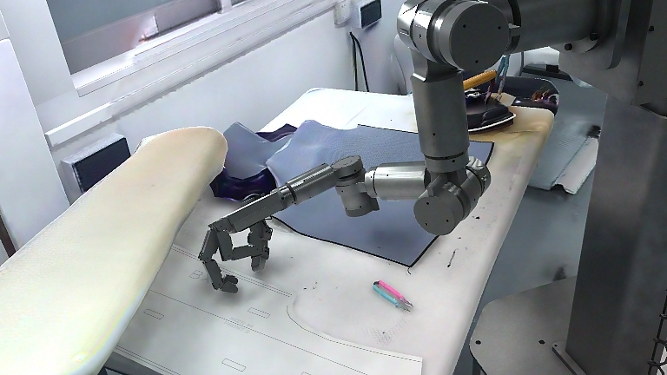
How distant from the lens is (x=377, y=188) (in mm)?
1115

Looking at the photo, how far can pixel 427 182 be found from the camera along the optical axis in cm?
105.8

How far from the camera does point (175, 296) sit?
1.113m

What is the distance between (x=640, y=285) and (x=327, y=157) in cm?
74.6

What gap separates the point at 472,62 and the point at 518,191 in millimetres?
652

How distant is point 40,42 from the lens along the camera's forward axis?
1.419m

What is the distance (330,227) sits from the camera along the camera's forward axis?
1260mm

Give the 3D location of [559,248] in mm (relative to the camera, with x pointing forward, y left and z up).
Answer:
(2311, -872, -236)

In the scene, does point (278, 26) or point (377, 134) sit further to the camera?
point (278, 26)

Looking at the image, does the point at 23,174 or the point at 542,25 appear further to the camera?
the point at 23,174

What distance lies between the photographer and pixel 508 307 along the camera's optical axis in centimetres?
149.0

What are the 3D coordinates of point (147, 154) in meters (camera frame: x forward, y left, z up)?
(1.307, 0.406, 0.071)

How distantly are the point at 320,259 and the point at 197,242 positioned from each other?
10.81 inches

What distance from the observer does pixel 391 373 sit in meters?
0.917

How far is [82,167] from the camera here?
153.4 cm

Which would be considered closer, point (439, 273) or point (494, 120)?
point (439, 273)

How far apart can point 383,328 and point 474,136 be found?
2.383 feet
